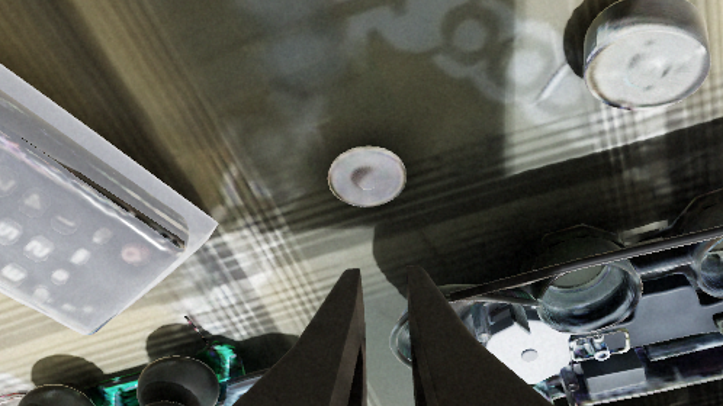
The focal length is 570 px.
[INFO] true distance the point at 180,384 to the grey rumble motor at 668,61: 6.4 inches
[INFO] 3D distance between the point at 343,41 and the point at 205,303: 4.0 inches
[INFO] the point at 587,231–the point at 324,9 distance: 3.9 inches
